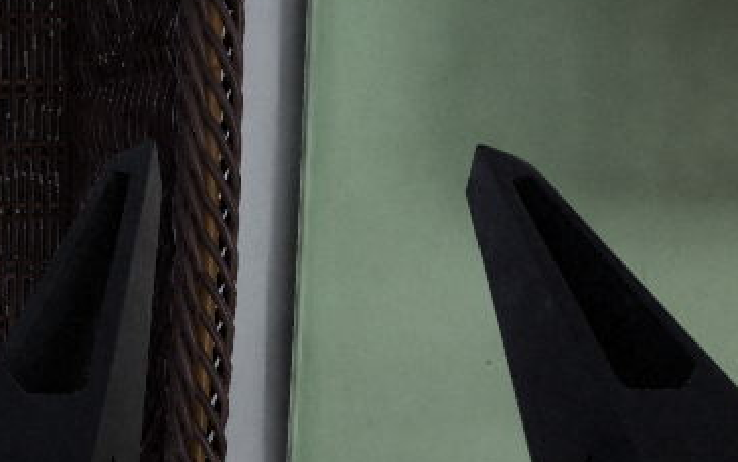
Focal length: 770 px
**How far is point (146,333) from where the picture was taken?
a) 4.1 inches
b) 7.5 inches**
a

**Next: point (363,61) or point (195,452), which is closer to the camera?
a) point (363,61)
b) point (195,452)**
b

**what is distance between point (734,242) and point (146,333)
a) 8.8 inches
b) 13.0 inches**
b

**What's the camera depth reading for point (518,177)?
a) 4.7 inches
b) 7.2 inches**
a

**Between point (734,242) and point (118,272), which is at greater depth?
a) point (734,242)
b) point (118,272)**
a

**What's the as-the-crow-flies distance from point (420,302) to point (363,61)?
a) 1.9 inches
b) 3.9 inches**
b

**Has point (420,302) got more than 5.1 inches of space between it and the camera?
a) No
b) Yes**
b

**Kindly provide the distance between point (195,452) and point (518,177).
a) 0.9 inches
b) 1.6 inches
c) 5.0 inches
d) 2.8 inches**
c

